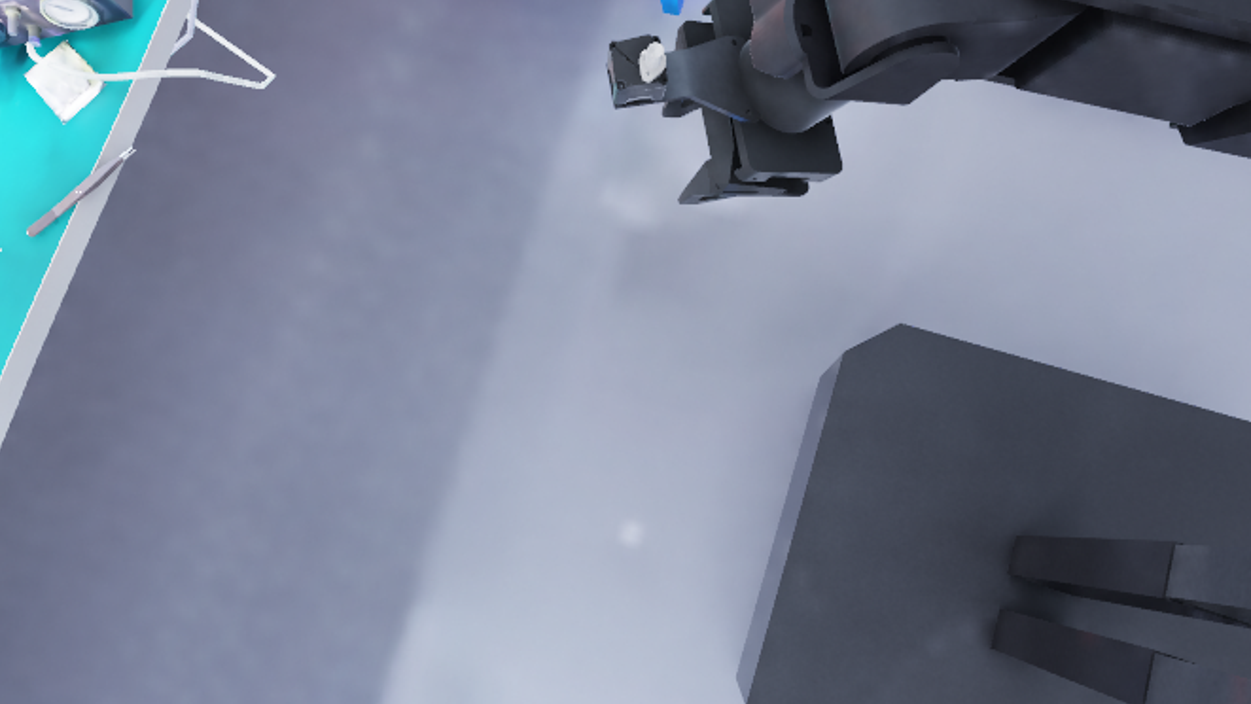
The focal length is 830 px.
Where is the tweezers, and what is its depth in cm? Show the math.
Pixel: (105, 171)
Endpoints: (29, 236), (132, 148)
Size in the image = sqrt((132 - 29)^2 + (236 - 148)^2) = 135 px
True size: about 11.9 cm
Depth = focal length * true size / size in the image = 830 * 11.9 / 135 = 73.2 cm
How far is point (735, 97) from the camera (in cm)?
42.6
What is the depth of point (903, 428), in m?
1.106
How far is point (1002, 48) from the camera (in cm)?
37.7
